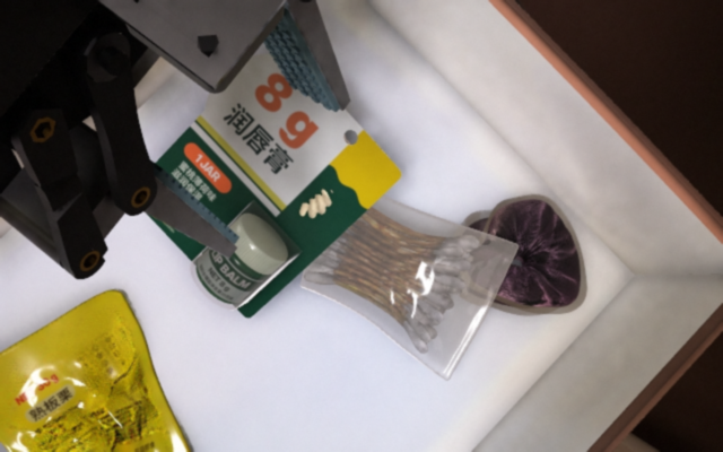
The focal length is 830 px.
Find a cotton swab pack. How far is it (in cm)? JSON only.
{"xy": [416, 268], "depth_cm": 38.3}
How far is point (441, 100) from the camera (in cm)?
43.3
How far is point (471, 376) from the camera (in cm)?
42.7
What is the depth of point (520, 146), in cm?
42.1
